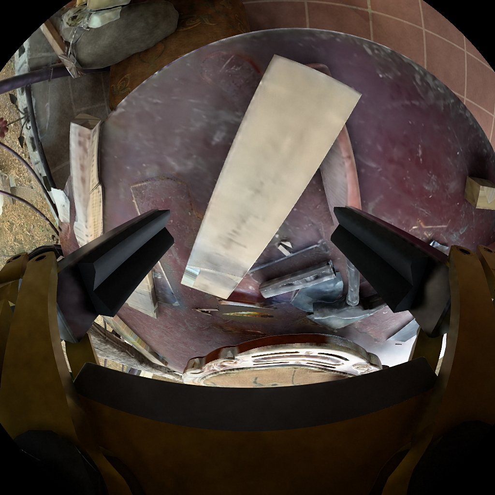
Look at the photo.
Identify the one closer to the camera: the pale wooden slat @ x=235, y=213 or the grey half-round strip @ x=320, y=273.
the pale wooden slat
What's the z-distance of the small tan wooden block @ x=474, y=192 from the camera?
13.4cm
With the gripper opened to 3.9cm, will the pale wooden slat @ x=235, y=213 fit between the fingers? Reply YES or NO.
NO
